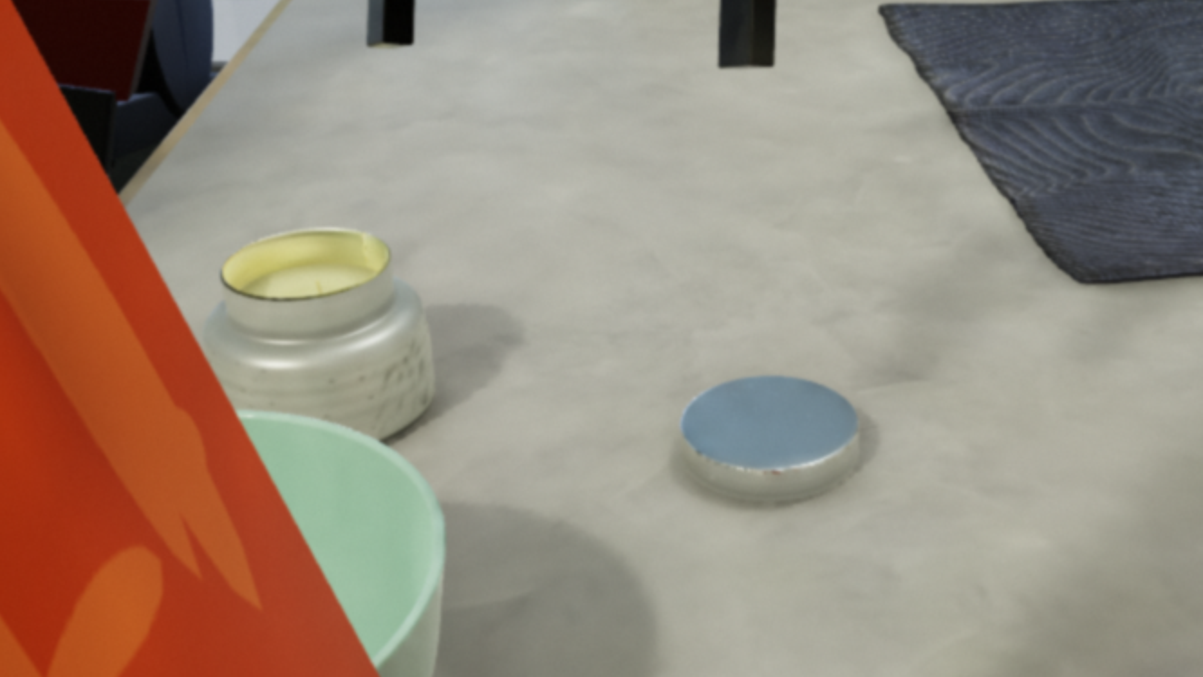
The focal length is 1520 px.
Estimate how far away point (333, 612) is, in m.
0.226
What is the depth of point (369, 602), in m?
0.421
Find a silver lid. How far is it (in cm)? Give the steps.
Position in the image: (757, 443)
Edges: (681, 438), (857, 438)
Size in the image = 857 - 681 = 176 px
Actual size ≈ 6.2 cm
Distance = focal length · actual size / size in the image = 1520 · 6.2 / 176 = 53.5 cm
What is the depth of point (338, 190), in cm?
75.8
